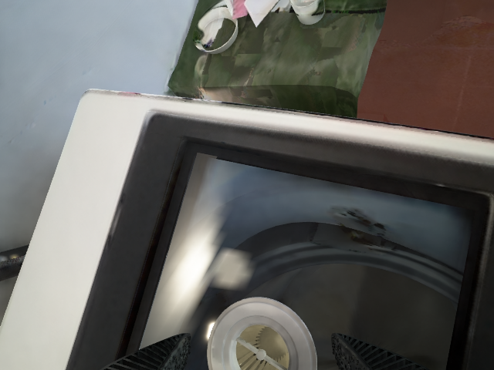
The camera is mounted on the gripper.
Getting the TCP in line with pixel (x=478, y=167) takes 0.133 metres right and 0.095 metres up.
The forward offset of pixel (x=9, y=265) from the gripper's fingertips along the approach axis is 0.246 metres.
The gripper is lined up with pixel (x=90, y=351) once it moves 0.131 metres left and 0.052 metres down.
The lateral move that lines the hand up with pixel (x=9, y=265) is 0.326 metres left.
The forward offset of pixel (x=90, y=351) from the gripper's fingertips along the approach axis is 0.059 metres.
Pixel (x=478, y=167) has a depth from the camera of 0.202 metres.
